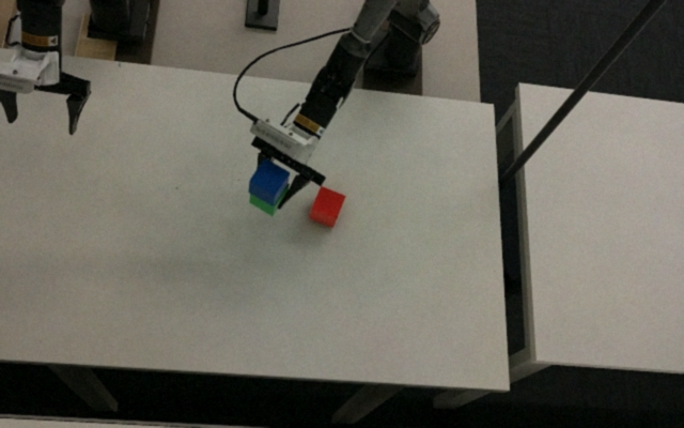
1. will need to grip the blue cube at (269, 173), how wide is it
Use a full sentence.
Width-wise, the blue cube at (269, 173) comes in at 6 cm.
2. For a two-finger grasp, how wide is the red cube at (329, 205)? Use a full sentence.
To fit around the red cube at (329, 205), the fingers should spread 5 cm.
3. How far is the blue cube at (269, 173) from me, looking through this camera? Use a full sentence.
From the viewpoint of this photo, the blue cube at (269, 173) is 126 cm away.
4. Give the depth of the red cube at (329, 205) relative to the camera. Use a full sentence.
As far as I can tell, the red cube at (329, 205) is 138 cm from the camera.
